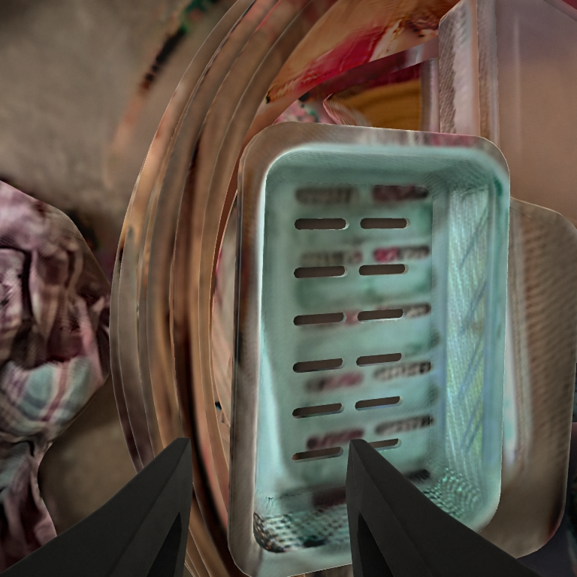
### Estimate depth: the spot at pixel (327,176). In mm, please. Digits only.
176

### what is distance of the light green soap dish at (344,173) to the camera
In mm, please. Digits only.
177

### From this vantage point, how far off is the spot at pixel (294,172) (mm)? Digits only.
172

### Which of these two is further from the camera: the spot at pixel (401,539), the spot at pixel (253,2)?
spot at pixel (253,2)

### Which one is closer to the lens, the spot at pixel (16,231) or the spot at pixel (198,223), in this image?
spot at pixel (198,223)

### More than 400 millimeters between the camera and the spot at pixel (566,240)?
No.

### how far is it the spot at pixel (566,240) to the light green soap dish at (344,173)
In mm, please. Digits only.
105

### What is the direct line distance between the spot at pixel (401,539) and the spot at pixel (253,2) (mm)? Digits only.
207

